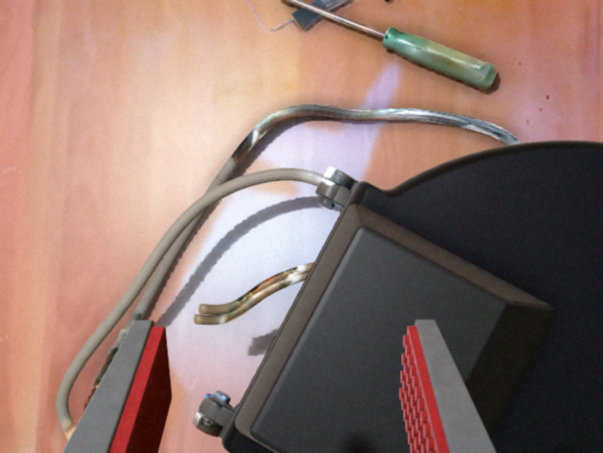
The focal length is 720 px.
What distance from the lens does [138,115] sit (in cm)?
47.1

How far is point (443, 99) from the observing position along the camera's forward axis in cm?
45.2

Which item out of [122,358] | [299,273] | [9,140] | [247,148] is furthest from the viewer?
[9,140]

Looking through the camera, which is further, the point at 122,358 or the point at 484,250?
the point at 484,250

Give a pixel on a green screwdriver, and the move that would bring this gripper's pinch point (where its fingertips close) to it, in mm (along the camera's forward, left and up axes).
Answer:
(473, 75), offset (261, -109, 124)

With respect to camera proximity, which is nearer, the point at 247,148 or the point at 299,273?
the point at 299,273

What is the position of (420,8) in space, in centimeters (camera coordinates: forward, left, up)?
(45.9, -7.6, 14.0)

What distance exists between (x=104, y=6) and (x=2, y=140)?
0.112m

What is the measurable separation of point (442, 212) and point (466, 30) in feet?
0.544

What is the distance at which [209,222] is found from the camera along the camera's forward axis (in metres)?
0.460

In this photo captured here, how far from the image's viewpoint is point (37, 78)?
48.1 centimetres

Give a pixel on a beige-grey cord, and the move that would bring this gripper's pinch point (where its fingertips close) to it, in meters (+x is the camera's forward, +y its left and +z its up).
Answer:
(216,193), offset (0.229, 0.044, 0.050)

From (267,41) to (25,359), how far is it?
25.8 cm

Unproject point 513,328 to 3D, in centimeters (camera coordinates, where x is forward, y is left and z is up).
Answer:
(30.7, -9.1, -4.4)

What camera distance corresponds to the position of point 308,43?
46.4 centimetres

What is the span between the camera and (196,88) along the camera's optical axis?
46.9 centimetres

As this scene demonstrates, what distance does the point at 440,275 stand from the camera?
299mm

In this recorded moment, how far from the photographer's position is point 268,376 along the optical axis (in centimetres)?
32.2
